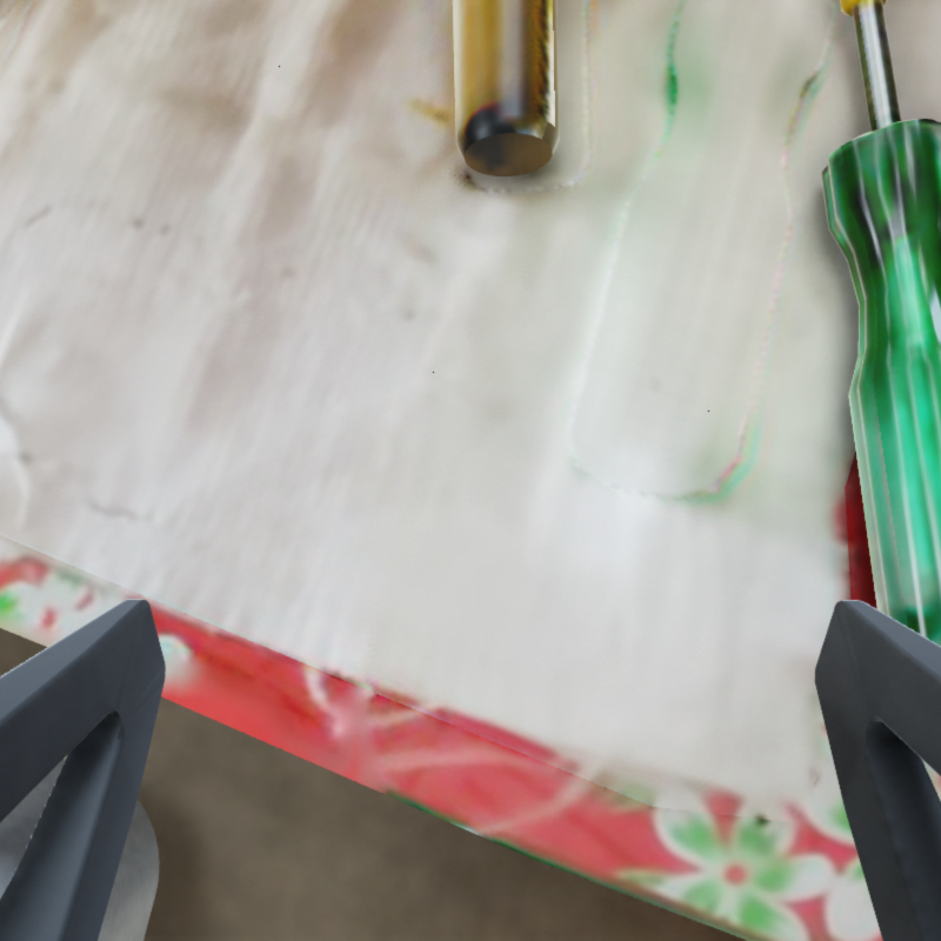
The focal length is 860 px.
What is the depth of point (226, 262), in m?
0.182
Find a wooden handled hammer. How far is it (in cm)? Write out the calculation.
Location: (508, 94)
Endpoints: (455, 88), (558, 86)
Size in pixels = sqrt((558 - 455)^2 + (88 - 86)^2) = 103 px
True size: about 2.0 cm
Distance = focal length * true size / size in pixels = 860 * 2.0 / 103 = 16.7 cm
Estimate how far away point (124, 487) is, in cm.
17.7
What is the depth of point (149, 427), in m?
0.179
